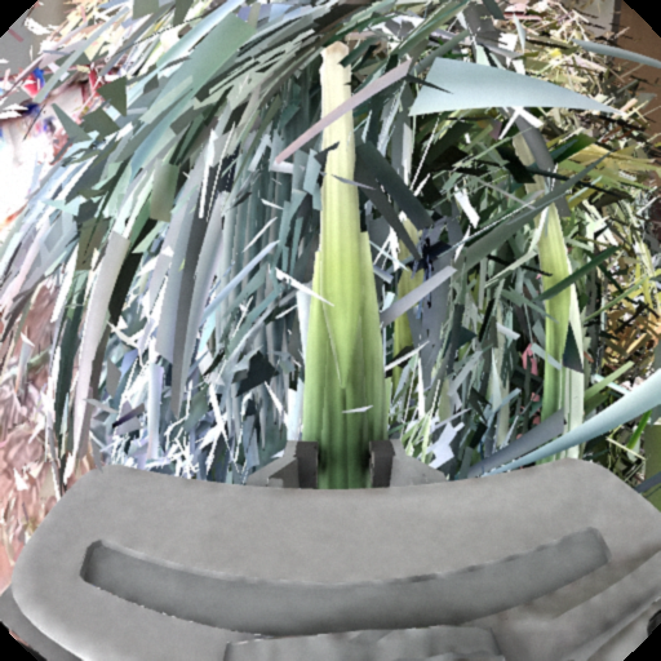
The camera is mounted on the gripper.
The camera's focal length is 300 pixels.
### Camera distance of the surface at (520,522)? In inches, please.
2.5 inches.

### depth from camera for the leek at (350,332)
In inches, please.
5.7 inches from the camera.

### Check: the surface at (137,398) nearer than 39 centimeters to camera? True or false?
true

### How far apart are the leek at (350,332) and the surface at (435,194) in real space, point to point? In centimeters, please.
roughly 10.0 centimeters

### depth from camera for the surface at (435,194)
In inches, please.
6.4 inches.

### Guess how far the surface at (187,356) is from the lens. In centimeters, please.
About 12.6 centimeters from the camera.

